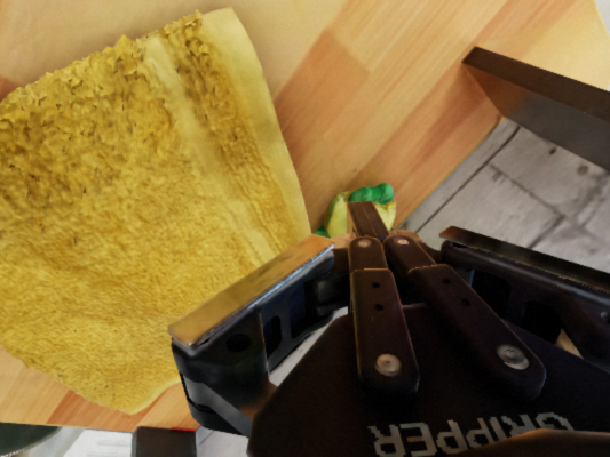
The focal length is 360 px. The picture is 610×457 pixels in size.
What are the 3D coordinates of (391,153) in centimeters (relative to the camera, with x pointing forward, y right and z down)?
(19.3, 4.7, -4.0)

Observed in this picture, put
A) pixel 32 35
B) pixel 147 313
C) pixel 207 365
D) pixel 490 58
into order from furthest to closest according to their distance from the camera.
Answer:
pixel 147 313 → pixel 490 58 → pixel 32 35 → pixel 207 365

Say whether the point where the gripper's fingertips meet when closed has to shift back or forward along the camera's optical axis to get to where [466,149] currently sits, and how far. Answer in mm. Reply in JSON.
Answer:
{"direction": "forward", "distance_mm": 33}

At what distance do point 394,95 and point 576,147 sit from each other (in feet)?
0.268

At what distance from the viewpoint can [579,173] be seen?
160 millimetres

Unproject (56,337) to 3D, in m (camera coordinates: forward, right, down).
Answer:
(0.175, -0.122, 0.054)

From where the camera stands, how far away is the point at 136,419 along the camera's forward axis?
274mm

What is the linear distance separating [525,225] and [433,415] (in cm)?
13.1

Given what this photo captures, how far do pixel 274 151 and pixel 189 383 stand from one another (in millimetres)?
95

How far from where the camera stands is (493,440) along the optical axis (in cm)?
6.5

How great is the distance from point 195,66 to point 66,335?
0.473 ft

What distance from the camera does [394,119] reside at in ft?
0.593

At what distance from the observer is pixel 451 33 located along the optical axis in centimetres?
16.3

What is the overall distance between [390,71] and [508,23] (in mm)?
60

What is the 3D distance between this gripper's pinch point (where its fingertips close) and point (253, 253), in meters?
0.055

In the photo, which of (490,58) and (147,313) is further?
(147,313)

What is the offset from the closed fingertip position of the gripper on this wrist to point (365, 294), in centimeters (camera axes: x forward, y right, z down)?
(-7.7, -1.0, 2.3)

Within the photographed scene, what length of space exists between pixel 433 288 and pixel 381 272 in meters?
0.014

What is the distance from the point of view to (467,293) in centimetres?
9.3

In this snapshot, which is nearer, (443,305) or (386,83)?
(443,305)

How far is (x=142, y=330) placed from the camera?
0.189 meters

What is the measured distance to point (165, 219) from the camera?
155 millimetres

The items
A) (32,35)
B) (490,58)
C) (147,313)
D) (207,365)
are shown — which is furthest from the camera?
(147,313)

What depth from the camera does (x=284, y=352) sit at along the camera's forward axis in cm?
11.4

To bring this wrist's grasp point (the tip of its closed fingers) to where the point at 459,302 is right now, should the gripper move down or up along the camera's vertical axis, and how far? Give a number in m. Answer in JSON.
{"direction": "down", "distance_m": 0.024}

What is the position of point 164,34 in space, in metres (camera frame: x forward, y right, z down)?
(0.122, -0.048, -0.066)

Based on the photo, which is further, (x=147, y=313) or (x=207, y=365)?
(x=147, y=313)
